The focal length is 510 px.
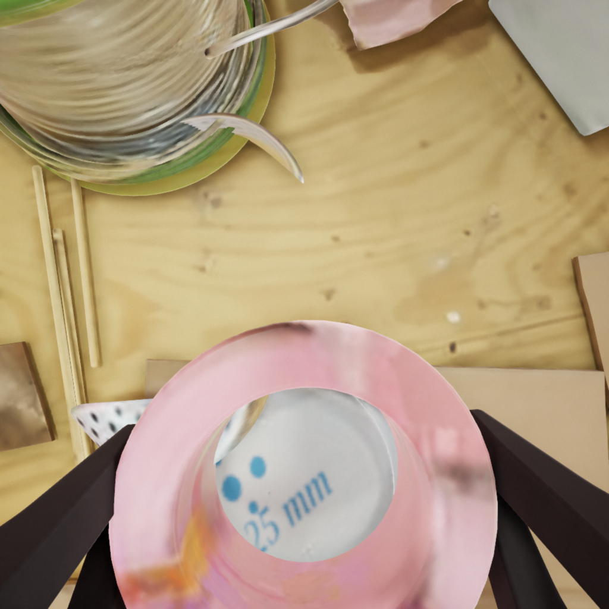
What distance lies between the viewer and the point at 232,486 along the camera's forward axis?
14.2cm

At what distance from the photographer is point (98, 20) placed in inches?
3.81

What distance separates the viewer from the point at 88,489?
7.9 cm

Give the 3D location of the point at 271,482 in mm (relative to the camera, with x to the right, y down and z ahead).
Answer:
(-9, 50, 142)

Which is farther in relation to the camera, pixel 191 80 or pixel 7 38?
pixel 191 80

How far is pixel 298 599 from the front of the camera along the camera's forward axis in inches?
4.25

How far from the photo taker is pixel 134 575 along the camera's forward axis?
8.8 centimetres

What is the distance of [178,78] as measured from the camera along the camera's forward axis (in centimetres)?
13.2

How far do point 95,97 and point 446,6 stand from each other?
108mm

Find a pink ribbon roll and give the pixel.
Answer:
(407, 565)

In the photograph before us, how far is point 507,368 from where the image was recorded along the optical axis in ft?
0.566

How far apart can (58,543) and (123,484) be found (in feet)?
0.062

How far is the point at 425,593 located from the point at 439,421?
0.030m

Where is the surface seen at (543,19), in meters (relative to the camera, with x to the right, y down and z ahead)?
(0.074, -0.088, 0.159)

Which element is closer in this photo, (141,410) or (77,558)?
(77,558)

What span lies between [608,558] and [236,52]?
0.153 metres

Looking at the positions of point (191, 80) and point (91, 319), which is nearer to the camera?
point (191, 80)

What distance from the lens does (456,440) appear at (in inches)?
3.56

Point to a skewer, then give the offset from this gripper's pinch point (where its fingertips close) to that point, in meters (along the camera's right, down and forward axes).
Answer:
(69,391), offset (-0.078, 0.000, 0.061)
